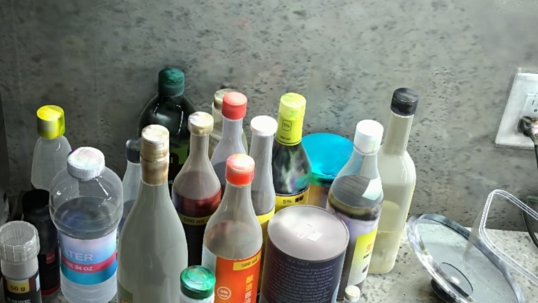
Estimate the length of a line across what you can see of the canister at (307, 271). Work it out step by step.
Real size ≈ 9.3 cm
Opposite edges: (263, 262), (340, 278)
Size in pixels = √((340 − 263)² + (278 − 262)²) = 79 px
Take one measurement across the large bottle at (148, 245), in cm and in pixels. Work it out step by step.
Real size ≈ 8.0 cm
Opposite edges: (118, 245), (187, 245)
Size in pixels = 187 − 118 = 69 px
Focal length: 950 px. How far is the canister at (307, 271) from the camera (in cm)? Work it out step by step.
Distance = focal length × real size / size in pixels = 950 × 9.3 / 79 = 111.8 cm
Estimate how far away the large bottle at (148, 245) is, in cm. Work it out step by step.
Distance = focal length × real size / size in pixels = 950 × 8.0 / 69 = 110.1 cm
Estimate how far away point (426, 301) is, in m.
1.24
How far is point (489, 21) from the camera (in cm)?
113.7
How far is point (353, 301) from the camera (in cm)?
113.4
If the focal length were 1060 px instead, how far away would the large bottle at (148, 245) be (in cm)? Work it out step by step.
Distance = focal length × real size / size in pixels = 1060 × 8.0 / 69 = 122.9 cm
